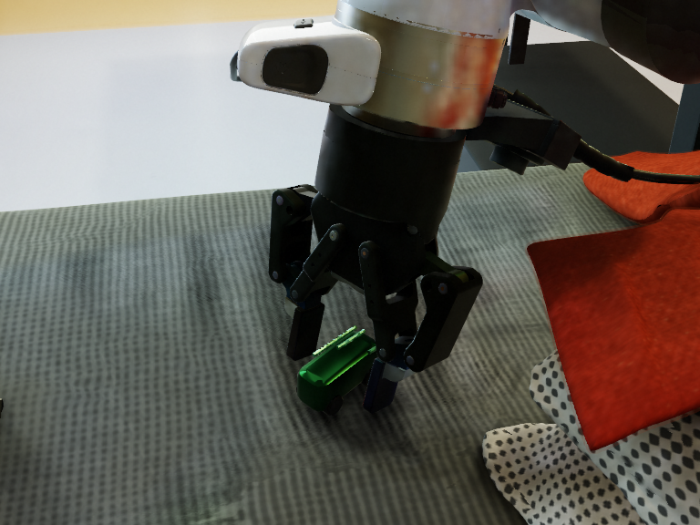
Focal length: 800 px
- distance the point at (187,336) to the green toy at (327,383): 12 centimetres
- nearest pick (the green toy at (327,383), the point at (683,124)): The green toy at (327,383)
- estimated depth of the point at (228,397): 51 centimetres
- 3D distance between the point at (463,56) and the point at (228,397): 26 centimetres
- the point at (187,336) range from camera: 54 centimetres
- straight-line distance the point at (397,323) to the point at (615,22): 19 centimetres
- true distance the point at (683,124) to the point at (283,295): 68 centimetres
